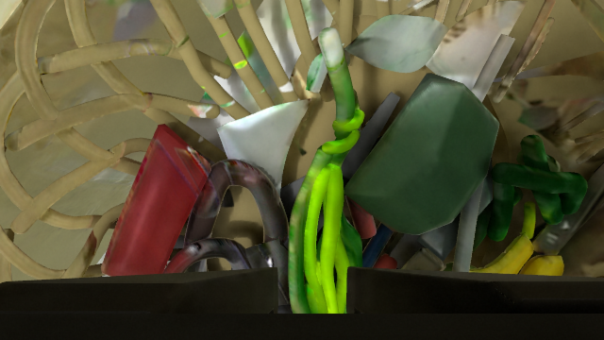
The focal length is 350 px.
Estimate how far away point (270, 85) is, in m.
0.185
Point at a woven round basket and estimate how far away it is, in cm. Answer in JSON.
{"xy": [303, 122], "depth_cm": 18.1}
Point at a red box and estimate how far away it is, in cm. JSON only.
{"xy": [143, 212], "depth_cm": 15.3}
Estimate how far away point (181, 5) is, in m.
0.467
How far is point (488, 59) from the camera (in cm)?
16.0
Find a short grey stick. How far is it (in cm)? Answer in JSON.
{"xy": [486, 73], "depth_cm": 16.1}
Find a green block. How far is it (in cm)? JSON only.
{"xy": [433, 182], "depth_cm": 14.1}
